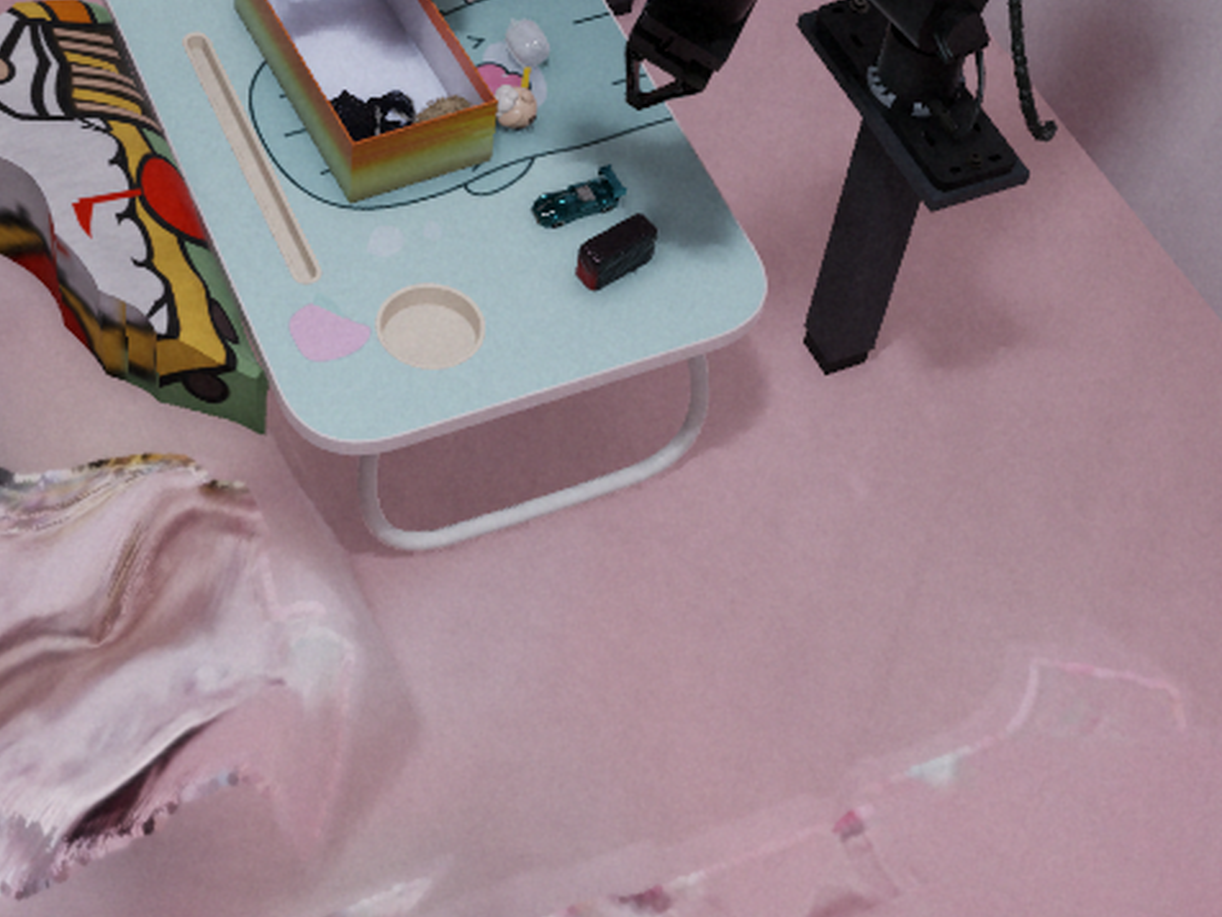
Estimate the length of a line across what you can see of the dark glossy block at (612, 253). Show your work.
Physical span ≈ 7.2 cm
Edge pixels: (575, 275), (656, 229)
Span in the image = √((656 − 575)² + (275 − 229)²) = 93 px
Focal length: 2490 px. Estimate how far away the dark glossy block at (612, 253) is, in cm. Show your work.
Depth = focal length × physical span ÷ span in the image = 2490 × 7.2 ÷ 93 = 192.8 cm
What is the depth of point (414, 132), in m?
1.94
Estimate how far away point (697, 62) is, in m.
1.71
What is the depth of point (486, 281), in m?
1.93
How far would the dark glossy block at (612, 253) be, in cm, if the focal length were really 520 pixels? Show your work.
Depth = focal length × physical span ÷ span in the image = 520 × 7.2 ÷ 93 = 40.3 cm
